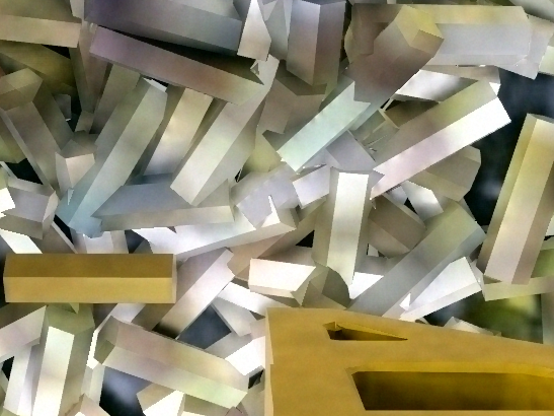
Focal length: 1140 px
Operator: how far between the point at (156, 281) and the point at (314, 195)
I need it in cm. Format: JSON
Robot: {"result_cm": 1.4}
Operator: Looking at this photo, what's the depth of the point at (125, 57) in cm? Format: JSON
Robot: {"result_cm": 8.4}
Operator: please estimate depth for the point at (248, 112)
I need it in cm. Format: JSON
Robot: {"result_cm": 8.6}
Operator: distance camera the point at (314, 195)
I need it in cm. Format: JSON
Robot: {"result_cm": 8.8}
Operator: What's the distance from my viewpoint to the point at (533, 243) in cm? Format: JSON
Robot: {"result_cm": 9.1}
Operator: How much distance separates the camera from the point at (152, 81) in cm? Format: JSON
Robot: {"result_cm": 9.0}
